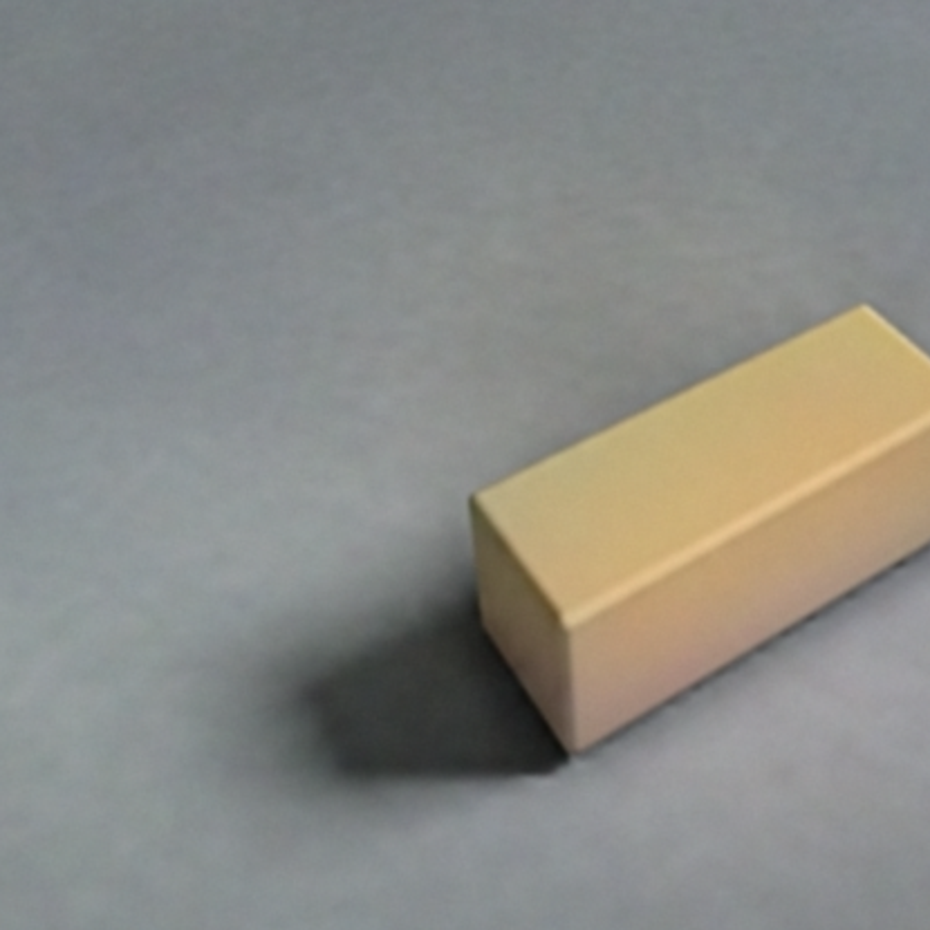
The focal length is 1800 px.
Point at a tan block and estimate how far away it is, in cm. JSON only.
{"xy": [588, 630], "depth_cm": 18.6}
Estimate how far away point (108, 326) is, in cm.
26.1
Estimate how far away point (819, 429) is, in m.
0.206
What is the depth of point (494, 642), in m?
0.208
